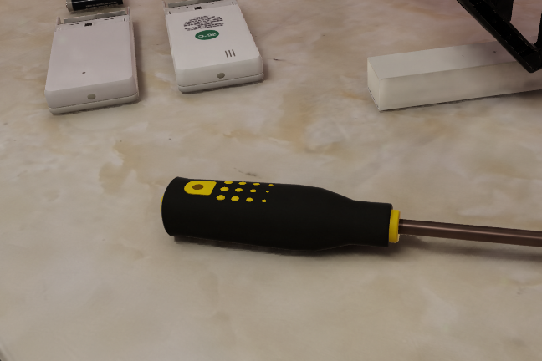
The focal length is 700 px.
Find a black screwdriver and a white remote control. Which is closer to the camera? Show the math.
Black screwdriver: pixel (228, 205), depth ~ 28.8 cm
White remote control: pixel (205, 44), depth ~ 43.9 cm
Comparison: 28.8 < 43.9
Closer: black screwdriver
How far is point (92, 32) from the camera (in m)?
0.47
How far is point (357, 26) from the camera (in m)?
0.49
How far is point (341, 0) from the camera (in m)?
0.53
